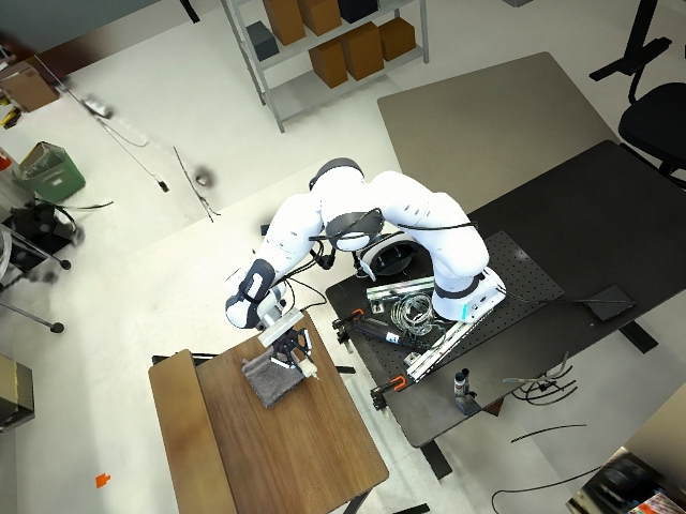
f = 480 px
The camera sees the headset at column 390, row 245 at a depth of 154 cm.
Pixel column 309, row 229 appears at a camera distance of 102 cm.
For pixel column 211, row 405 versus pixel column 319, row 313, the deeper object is pixel column 319, row 313.
